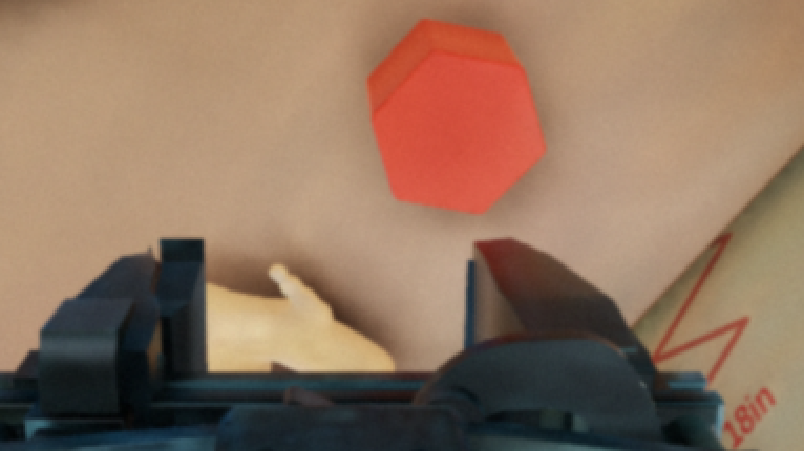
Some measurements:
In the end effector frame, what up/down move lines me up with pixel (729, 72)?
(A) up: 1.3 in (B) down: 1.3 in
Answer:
A
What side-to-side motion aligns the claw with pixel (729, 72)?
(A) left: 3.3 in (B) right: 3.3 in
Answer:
B
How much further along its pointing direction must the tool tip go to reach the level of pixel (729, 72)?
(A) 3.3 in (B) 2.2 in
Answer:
B
